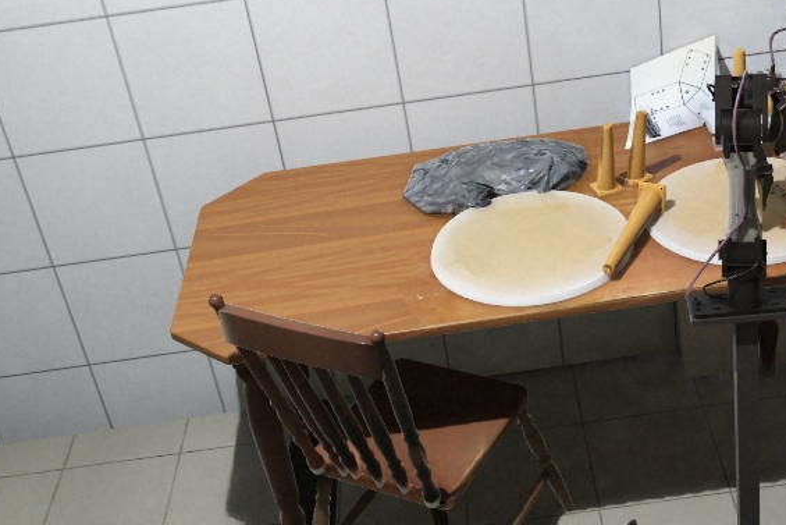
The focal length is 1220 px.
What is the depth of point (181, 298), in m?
2.604
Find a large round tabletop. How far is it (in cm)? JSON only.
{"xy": [569, 263], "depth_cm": 251.0}
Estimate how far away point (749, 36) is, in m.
3.002
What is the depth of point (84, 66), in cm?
291.0
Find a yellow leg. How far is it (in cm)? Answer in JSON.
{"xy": [636, 163], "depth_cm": 276.6}
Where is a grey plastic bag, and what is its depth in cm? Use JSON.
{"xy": [529, 163], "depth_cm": 282.0}
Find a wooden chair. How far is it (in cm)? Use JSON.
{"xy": [404, 428], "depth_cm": 228.4}
